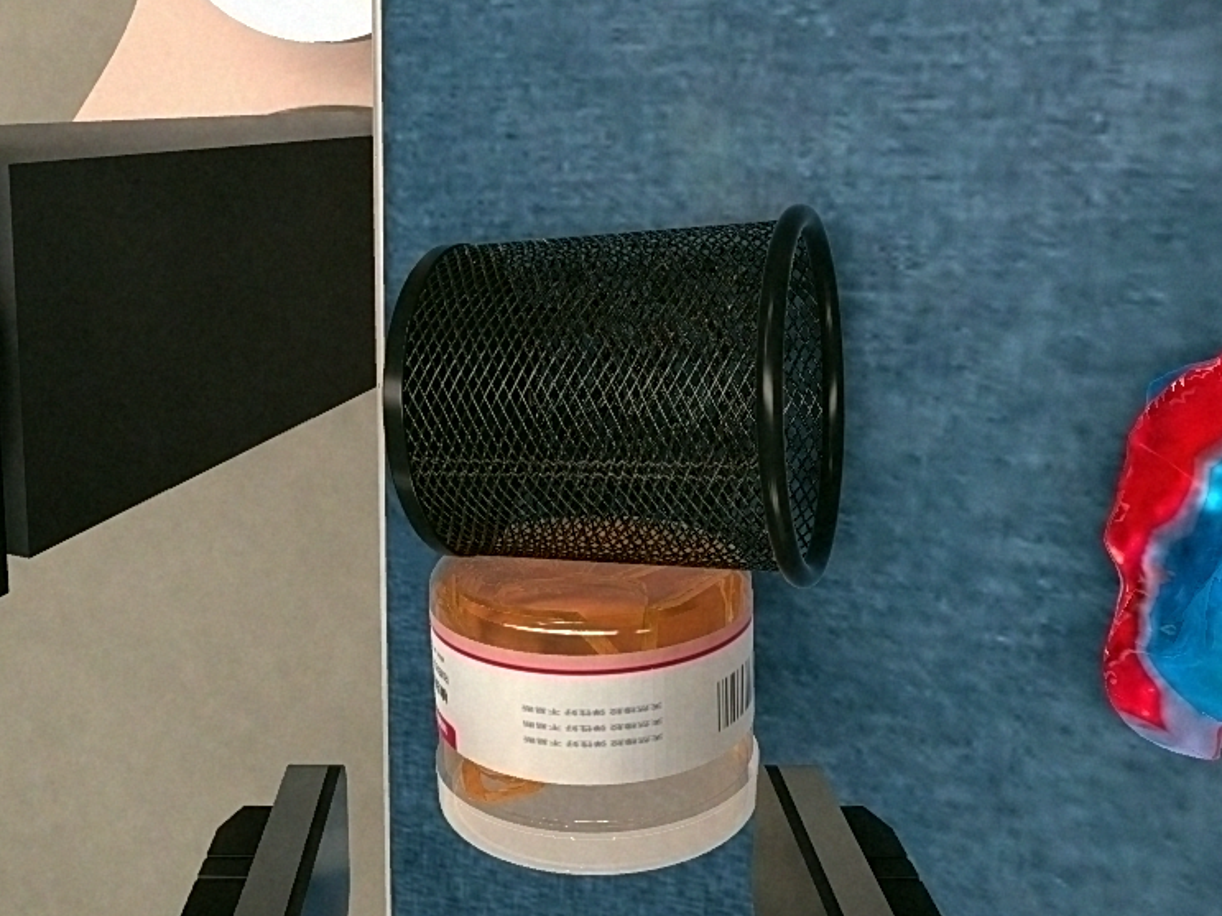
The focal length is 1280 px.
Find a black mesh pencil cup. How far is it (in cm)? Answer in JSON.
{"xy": [471, 469], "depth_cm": 33.7}
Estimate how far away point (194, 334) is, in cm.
54.3
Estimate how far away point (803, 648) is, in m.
0.367
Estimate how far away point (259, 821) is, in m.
0.151
